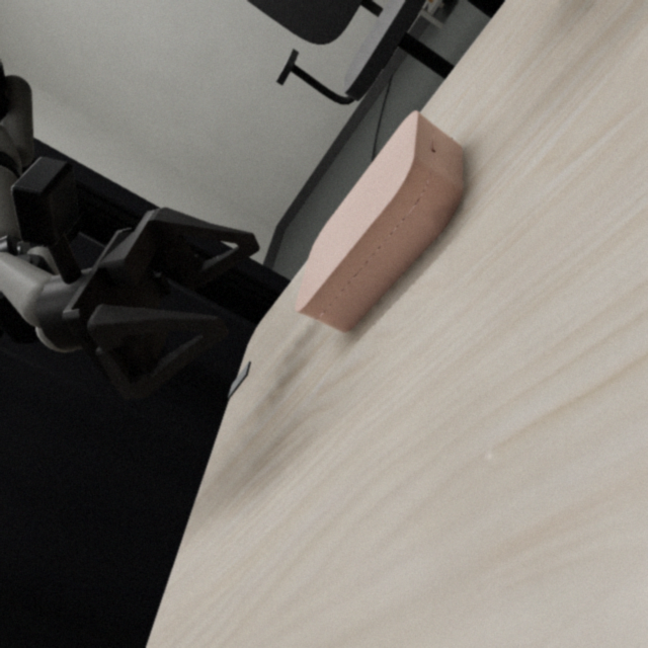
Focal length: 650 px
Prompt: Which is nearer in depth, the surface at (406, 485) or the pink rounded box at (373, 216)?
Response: The surface at (406, 485).

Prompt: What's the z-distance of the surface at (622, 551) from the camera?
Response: 5.7 in.

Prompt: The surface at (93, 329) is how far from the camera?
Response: 15.5 in.

